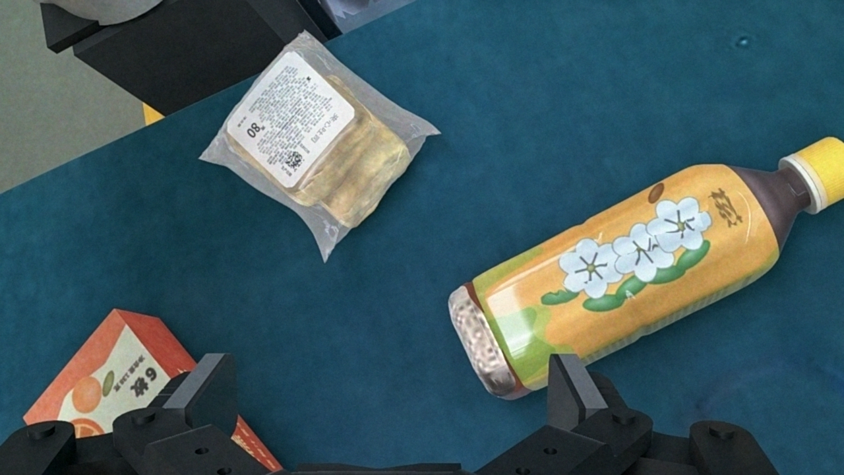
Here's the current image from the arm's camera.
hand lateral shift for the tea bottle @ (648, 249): Right: 0.115 m.
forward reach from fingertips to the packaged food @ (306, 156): 0.233 m.
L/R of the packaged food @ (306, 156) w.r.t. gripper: Left.
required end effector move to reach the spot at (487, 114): Right: 0.049 m, up: 0.065 m, forward: 0.266 m.
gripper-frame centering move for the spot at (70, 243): Left: 0.247 m, down: 0.029 m.
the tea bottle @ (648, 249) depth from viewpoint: 0.338 m.
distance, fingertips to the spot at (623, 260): 0.175 m.
